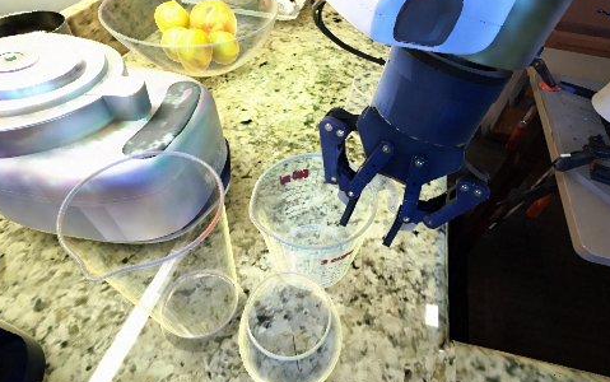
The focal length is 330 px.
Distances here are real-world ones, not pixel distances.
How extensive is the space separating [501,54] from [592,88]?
82.9 centimetres

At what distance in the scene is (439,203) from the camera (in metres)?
0.276

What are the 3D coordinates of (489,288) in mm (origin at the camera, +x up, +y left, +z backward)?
(-408, -778, -1319)

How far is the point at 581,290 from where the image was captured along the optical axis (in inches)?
51.27

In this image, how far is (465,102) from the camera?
0.184m

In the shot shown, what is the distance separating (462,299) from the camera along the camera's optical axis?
1.200m

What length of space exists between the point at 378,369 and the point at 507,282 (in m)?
1.308

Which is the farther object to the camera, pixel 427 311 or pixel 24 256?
pixel 24 256

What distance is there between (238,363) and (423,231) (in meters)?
0.264

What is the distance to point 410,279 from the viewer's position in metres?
0.379

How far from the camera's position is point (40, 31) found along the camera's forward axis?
20.23 inches

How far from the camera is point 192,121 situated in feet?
1.224

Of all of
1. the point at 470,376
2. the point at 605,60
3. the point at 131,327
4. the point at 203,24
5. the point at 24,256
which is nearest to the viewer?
the point at 470,376

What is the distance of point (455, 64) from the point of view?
17.4 centimetres

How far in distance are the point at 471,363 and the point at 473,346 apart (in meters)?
0.019

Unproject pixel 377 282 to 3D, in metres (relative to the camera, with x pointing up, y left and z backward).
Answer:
(-0.105, -0.086, -0.378)

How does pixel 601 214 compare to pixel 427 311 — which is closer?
pixel 427 311
